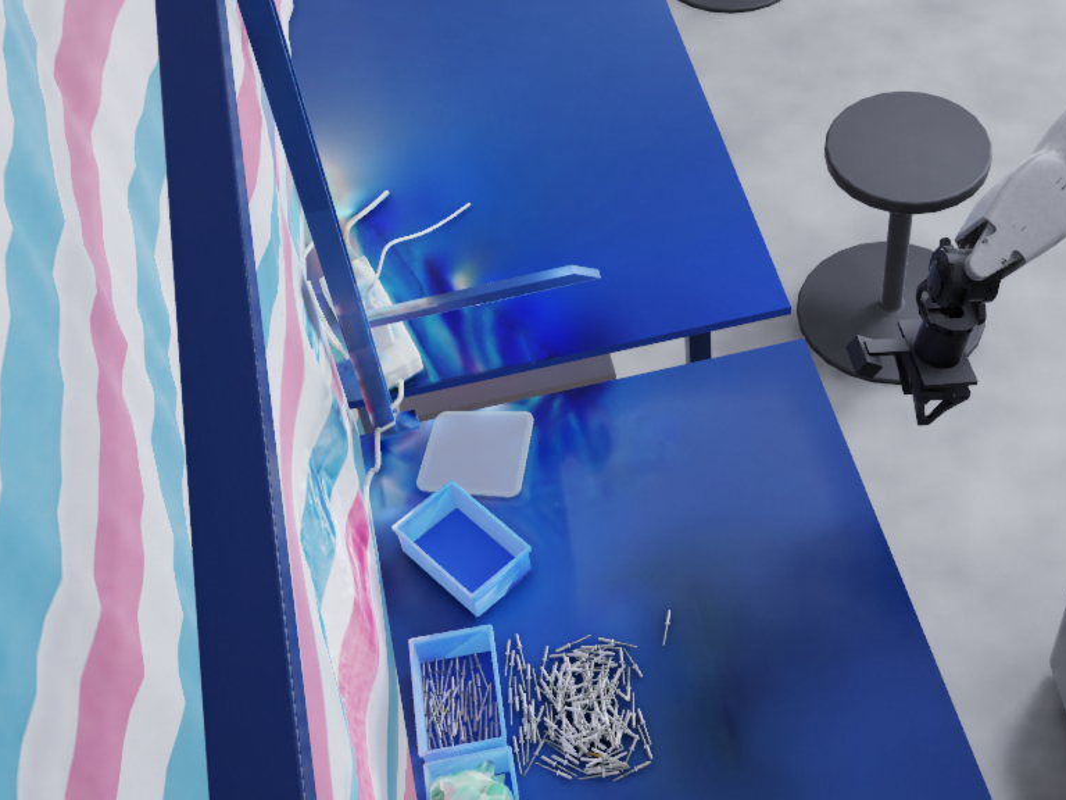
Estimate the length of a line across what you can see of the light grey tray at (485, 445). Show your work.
Actual size ≈ 13.1 cm
Opposite edges: (426, 448), (527, 455)
Apparent size = sqrt((527 - 426)^2 + (455 - 448)^2) = 101 px
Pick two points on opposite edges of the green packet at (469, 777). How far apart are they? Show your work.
Actual size ≈ 7.2 cm
Opposite edges: (430, 789), (493, 771)
Apparent size = sqrt((493 - 430)^2 + (789 - 771)^2) = 66 px
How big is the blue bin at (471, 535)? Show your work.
Actual size ≈ 15.2 cm
Opposite edges: (418, 505), (511, 588)
Apparent size = sqrt((511 - 418)^2 + (588 - 505)^2) = 125 px
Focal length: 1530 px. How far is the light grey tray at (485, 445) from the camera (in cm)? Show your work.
Depth = focal length * actual size / apparent size = 1530 * 13.1 / 101 = 198.4 cm
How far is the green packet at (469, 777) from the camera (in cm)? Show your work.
Depth = focal length * actual size / apparent size = 1530 * 7.2 / 66 = 166.9 cm
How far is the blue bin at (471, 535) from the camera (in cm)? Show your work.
Depth = focal length * actual size / apparent size = 1530 * 15.2 / 125 = 186.0 cm
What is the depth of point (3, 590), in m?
0.65
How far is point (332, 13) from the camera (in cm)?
252.8
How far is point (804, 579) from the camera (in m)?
1.83
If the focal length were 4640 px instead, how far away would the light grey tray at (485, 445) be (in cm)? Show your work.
Depth = focal length * actual size / apparent size = 4640 * 13.1 / 101 = 601.8 cm
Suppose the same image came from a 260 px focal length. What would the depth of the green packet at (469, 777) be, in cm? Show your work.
Depth = focal length * actual size / apparent size = 260 * 7.2 / 66 = 28.4 cm
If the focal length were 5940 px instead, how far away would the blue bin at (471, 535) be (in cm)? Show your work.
Depth = focal length * actual size / apparent size = 5940 * 15.2 / 125 = 722.3 cm
